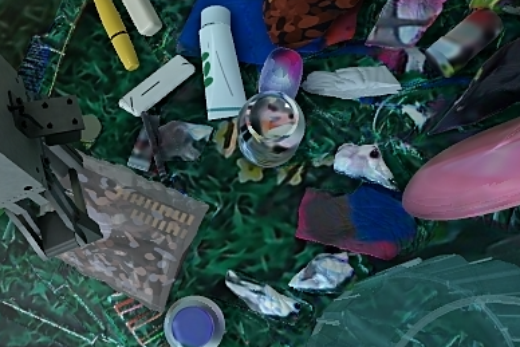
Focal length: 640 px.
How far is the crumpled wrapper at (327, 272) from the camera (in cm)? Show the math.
Physical span ≈ 5.3 cm
Endpoints: (296, 275), (355, 271)
Apparent span = √((355 − 296)² + (275 − 271)²) = 59 px
Depth = focal length × physical span / apparent span = 640 × 5.3 / 59 = 57.5 cm
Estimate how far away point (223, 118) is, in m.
0.615
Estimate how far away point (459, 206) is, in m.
0.477
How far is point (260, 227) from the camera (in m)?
0.592
